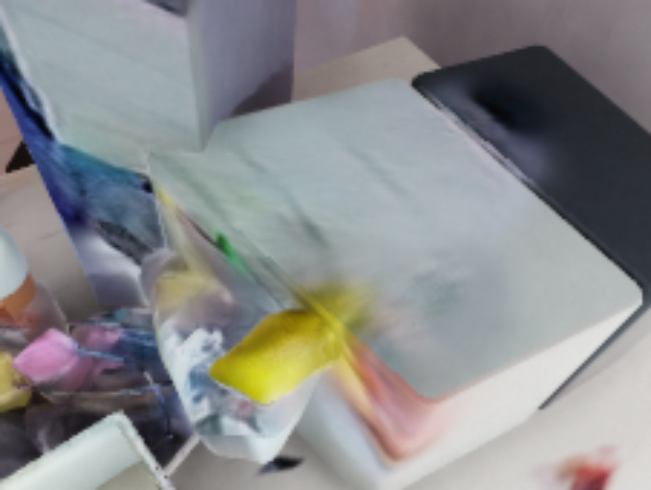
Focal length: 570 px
The white box @ (x=358, y=272) width?
A. 10.3 centimetres
B. 6.5 centimetres
C. 4.1 centimetres
A
Depth comparison between the black panel @ (x=502, y=96) and the white box @ (x=358, y=272): which is farther?
A. the white box
B. the black panel
B
